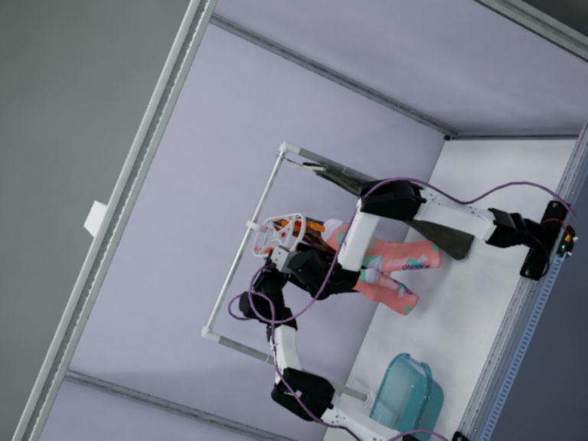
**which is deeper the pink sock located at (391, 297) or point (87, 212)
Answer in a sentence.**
My answer is point (87, 212).

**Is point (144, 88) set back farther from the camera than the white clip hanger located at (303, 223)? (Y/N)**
Y

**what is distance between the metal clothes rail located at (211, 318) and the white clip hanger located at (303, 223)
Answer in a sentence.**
I'd say 0.39 m.

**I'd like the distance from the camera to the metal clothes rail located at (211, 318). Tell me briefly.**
Approximately 2.03 m.

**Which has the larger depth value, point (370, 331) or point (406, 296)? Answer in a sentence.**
The more distant is point (370, 331).

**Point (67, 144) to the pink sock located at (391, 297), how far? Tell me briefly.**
Just about 1.83 m.

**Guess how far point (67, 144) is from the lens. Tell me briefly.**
Estimated at 3.22 m.

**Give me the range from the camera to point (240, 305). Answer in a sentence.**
Its depth is about 1.93 m.

